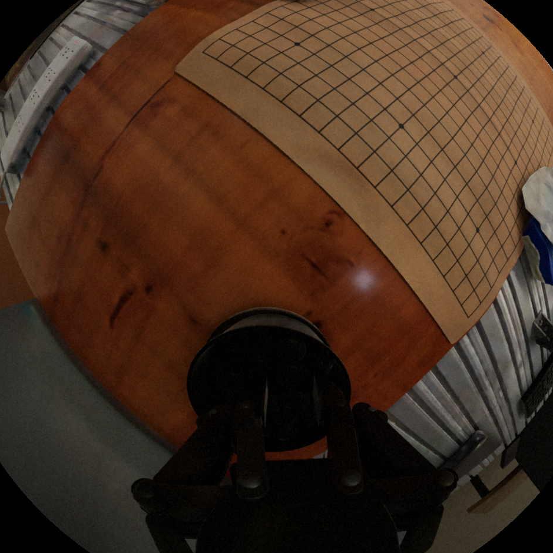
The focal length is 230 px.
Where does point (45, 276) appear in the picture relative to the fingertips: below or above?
above
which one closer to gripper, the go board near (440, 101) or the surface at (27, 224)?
go board near (440, 101)
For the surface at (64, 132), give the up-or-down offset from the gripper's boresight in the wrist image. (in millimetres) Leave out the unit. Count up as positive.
+258
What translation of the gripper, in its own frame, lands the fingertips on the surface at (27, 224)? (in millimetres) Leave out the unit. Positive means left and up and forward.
+378, +141, +61
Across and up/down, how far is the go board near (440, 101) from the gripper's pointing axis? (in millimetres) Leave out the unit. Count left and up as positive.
-168, +261
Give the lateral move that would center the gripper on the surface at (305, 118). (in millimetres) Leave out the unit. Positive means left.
-14
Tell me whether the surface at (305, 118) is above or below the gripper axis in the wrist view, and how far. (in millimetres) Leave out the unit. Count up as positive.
+206
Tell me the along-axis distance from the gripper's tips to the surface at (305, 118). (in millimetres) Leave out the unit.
51
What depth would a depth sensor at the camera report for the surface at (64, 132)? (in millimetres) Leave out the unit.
173
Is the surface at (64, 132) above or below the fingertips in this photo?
above
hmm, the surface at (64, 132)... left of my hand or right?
left
